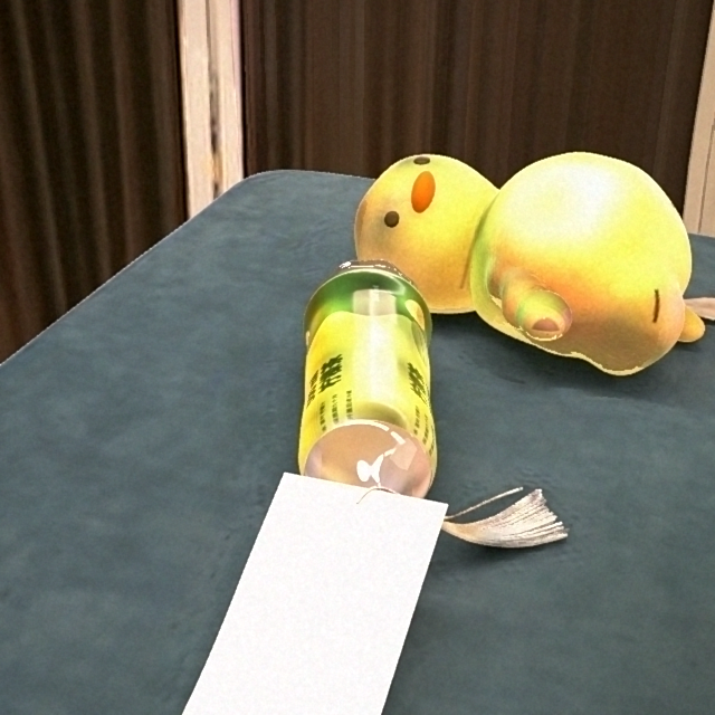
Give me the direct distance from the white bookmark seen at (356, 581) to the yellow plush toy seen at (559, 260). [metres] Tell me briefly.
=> Around 0.25 meters.
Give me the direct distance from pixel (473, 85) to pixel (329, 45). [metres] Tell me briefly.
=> Around 0.17 meters.
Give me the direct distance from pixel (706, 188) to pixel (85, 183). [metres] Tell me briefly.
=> Around 0.73 meters.
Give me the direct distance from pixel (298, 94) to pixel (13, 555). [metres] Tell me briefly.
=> Around 0.82 meters.
